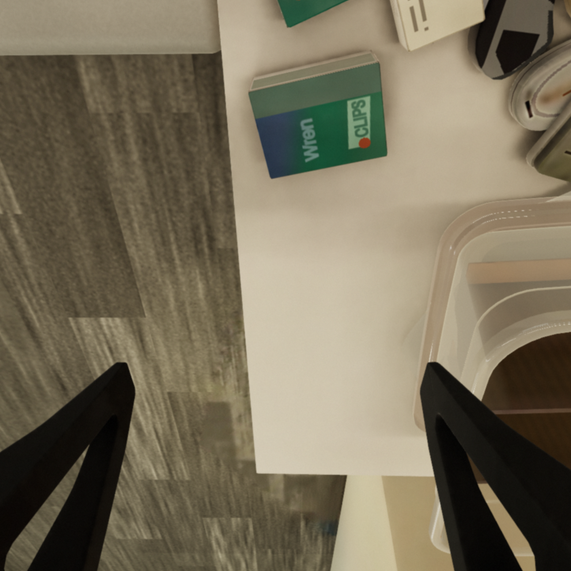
I'm wondering how far the spot at x=42, y=357 is from the spot at x=216, y=232. Report lengths in m. A rough figure will do. Reply in plain English.
Answer:
Looks like 0.8 metres.
I'm wondering how far the spot at x=378, y=354 is from the spot at x=246, y=404. Report lengths in m. A rough figure will do. Reply in plain English.
Answer:
Looks like 1.3 metres.
I'm wondering how far the spot at x=190, y=435 is from the spot at x=240, y=235. Report lengths in m. A rough figure will do. Reply in plain English.
Answer:
Looks like 1.6 metres.
Determine whether the spot at x=246, y=404 is located at a distance greater than 3 metres from the camera. Write 1 for yes and 0 for no.
Answer:
0
Which is the more distant of the spot at x=378, y=354 and the spot at x=232, y=16? Reply in plain English.
Answer:
The spot at x=378, y=354 is deeper.
From where the camera sits, does the spot at x=190, y=435 lie nearer than the spot at x=240, y=235? Write 1 for yes and 0 for no.
Answer:
0
how far away is the spot at x=42, y=357 from the camera in this shot
Report lengths in m. A rough figure will do. Reply in plain English.
Answer:
Close to 1.5 metres.
